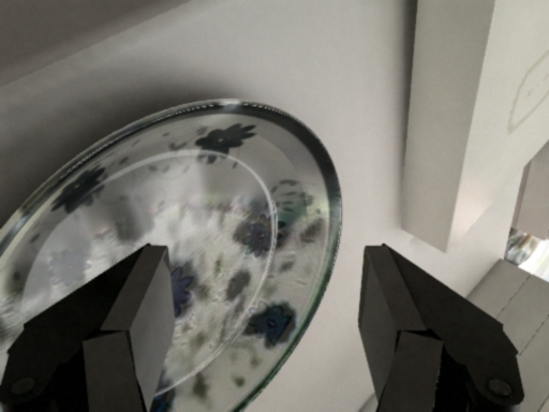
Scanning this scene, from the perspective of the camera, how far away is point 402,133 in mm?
318

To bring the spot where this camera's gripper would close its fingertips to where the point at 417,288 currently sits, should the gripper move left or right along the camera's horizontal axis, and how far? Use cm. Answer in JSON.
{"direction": "right", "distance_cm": 3.6}

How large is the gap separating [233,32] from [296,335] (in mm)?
169

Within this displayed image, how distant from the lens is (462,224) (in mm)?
352

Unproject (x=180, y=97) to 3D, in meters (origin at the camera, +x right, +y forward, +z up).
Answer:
(-0.037, 0.186, 0.043)

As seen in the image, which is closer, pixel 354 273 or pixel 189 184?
pixel 189 184

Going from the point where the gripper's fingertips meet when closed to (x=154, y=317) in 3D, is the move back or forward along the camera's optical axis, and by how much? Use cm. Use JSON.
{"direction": "back", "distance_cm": 2.1}

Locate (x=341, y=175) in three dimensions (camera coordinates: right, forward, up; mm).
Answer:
(41, 288, 19)

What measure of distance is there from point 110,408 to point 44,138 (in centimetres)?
11.0

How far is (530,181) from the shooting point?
2.133 feet

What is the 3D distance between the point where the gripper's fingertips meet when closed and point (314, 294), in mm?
138

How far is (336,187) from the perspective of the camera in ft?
0.763

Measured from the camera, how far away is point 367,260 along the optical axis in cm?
12.4

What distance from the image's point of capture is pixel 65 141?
162 mm

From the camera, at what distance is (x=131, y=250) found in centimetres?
19.4

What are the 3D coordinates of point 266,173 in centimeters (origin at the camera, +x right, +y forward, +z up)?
(-0.4, 22.9, 1.6)

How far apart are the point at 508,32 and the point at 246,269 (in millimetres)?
190

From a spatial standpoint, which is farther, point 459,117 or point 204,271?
point 459,117

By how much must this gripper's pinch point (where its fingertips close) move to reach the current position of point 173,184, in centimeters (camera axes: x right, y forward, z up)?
(-4.0, 5.9, 3.1)

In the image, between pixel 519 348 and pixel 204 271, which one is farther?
pixel 519 348

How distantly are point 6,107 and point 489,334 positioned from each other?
0.148m

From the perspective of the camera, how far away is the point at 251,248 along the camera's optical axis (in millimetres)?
248

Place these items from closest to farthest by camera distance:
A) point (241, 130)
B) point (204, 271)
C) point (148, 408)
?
point (148, 408)
point (241, 130)
point (204, 271)

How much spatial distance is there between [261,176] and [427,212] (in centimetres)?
16.8

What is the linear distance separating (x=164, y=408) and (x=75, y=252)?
112 millimetres

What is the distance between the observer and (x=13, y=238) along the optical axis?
13.5 cm

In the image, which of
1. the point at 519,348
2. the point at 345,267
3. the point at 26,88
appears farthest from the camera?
the point at 519,348
